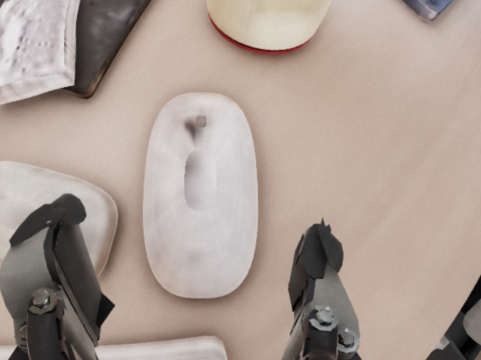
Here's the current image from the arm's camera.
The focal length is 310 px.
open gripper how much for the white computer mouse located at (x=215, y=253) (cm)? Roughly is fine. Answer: 6 cm
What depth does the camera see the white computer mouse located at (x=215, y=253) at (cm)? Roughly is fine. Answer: 16 cm
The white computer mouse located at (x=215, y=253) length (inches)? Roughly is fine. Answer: 5 in
